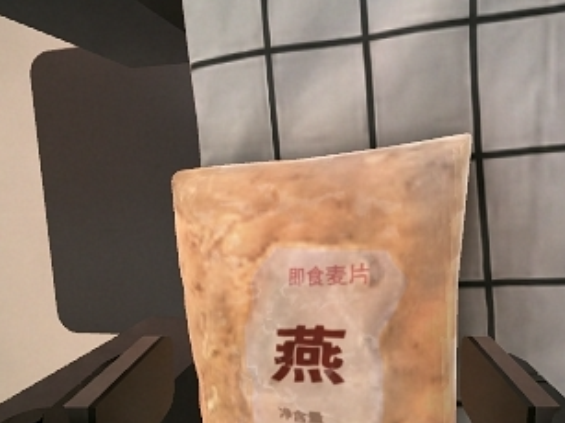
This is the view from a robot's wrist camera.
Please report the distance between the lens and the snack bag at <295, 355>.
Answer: About 13.0 centimeters.
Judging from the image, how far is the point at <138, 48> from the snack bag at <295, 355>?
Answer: About 46.7 centimeters.
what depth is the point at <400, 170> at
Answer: About 12.3 centimeters.
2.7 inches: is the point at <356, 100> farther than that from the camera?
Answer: Yes.
